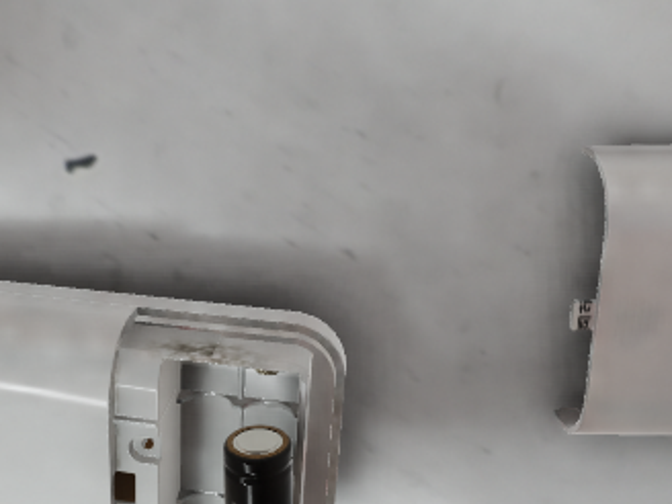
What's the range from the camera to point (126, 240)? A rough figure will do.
11 centimeters
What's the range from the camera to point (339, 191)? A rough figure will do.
11 centimeters
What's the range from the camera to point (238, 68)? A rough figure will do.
10 centimeters
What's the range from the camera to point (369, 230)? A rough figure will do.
11 centimeters
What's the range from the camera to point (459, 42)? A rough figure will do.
10 centimeters
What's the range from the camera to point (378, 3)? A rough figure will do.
9 centimeters
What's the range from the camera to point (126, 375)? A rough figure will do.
9 centimeters
